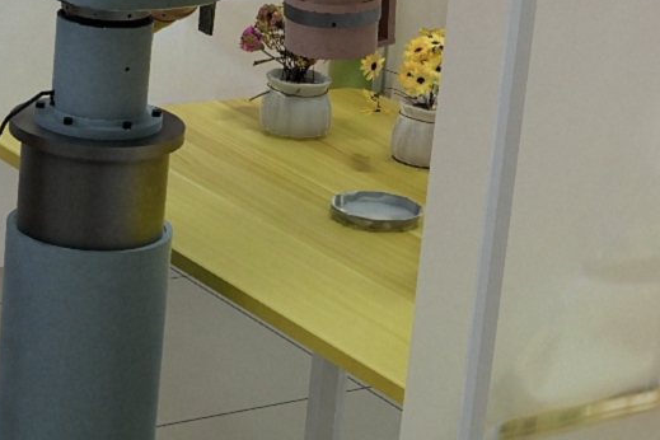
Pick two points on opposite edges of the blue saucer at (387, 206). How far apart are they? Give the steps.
Real size ≈ 10.8 cm
Edge pixels: (330, 204), (422, 215)
Apparent size = sqrt((422 - 330)^2 + (215 - 204)^2) = 93 px
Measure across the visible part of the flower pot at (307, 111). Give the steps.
Real size ≈ 18.2 cm
Edge pixels: (268, 5), (305, 137)
Apparent size = sqrt((305 - 268)^2 + (137 - 5)^2) = 137 px
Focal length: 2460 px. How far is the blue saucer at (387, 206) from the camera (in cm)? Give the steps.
Depth = focal length * real size / apparent size = 2460 * 10.8 / 93 = 285.7 cm
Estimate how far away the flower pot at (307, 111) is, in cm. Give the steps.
Depth = focal length * real size / apparent size = 2460 * 18.2 / 137 = 326.8 cm
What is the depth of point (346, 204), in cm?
294.6
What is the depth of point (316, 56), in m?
2.196
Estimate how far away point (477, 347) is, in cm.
216.3
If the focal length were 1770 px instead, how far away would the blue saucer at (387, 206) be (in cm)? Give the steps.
Depth = focal length * real size / apparent size = 1770 * 10.8 / 93 = 205.5 cm
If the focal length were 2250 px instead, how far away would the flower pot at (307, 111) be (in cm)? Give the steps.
Depth = focal length * real size / apparent size = 2250 * 18.2 / 137 = 298.9 cm
